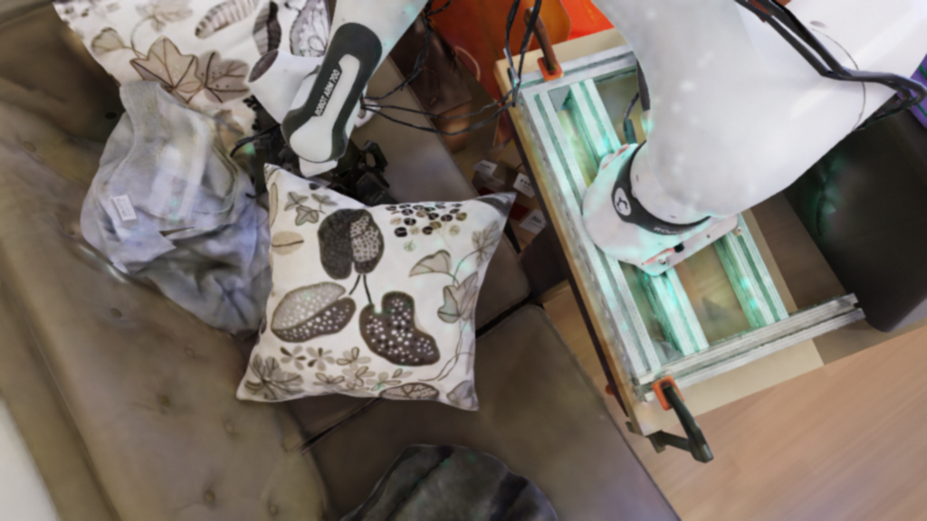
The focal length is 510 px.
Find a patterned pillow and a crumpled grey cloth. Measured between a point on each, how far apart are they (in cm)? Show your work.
Patterned pillow: at (377, 338), depth ≈ 84.1 cm
Crumpled grey cloth: at (160, 181), depth ≈ 87.9 cm
Offset across the image ≈ 46.6 cm
Depth offset = 87.9 - 84.1 = 3.8 cm
Total distance = sqrt(offset across the image^2 + depth offset^2) = sqrt(46.6^2 + 3.8^2) = 46.8 cm
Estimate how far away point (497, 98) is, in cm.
125.8
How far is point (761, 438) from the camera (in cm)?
150.8
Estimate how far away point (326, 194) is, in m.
0.876
